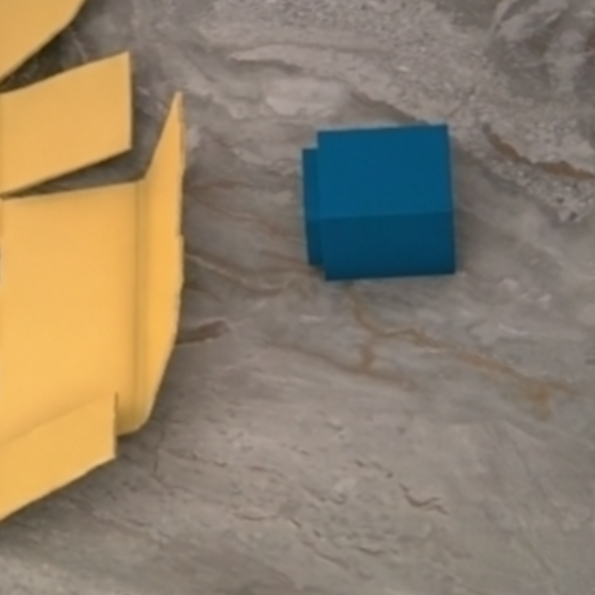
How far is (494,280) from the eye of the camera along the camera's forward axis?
1423 millimetres

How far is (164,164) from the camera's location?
1.412 meters

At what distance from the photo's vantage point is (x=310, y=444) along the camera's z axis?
1.393 m

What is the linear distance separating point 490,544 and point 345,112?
6.28 inches

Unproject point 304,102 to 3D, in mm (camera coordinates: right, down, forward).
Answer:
(2, -58, 1464)

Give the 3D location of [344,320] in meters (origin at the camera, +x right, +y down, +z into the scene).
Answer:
(0.014, 0.007, 1.417)

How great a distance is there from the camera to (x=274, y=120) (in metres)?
1.461

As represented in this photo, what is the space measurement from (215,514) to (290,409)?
4.1cm

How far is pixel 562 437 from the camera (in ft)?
4.559

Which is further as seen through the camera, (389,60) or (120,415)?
(389,60)

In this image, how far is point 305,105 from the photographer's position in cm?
146.3

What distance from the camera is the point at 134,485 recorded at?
4.552ft

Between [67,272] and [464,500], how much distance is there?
0.138m

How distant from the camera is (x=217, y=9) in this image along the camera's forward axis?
58.53 inches
